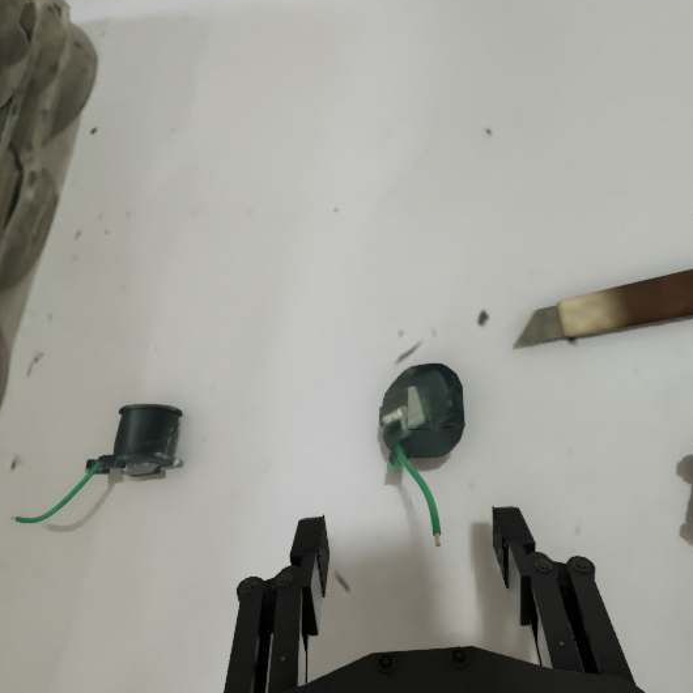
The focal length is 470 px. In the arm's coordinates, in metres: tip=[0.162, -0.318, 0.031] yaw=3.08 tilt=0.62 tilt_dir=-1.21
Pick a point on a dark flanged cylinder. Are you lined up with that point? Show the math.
Dark flanged cylinder: at (144, 434)
Spot straight below the gripper: (437, 508)
Error right in the image ≈ -0.142 m
Error up in the image ≈ 0.041 m
Image right, in the arm's axes = (cos(yaw), sin(yaw)) = (cos(3.08), sin(3.08)) = (-0.998, 0.062)
Image up, in the arm's axes = (-sin(yaw), cos(yaw)) = (-0.062, -0.998)
Move = error right × image right + error up × image up = -0.142 × (-0.998, 0.062) + 0.041 × (-0.062, -0.998) = (0.139, -0.050) m
Target = tip + move = (0.162, -0.318) + (0.139, -0.050) = (0.301, -0.368) m
Length of the move = √(0.139² + (-0.050)²) = 0.148 m
Lined up (within 0.02 m)? 0.148 ≥ 0.02, so no
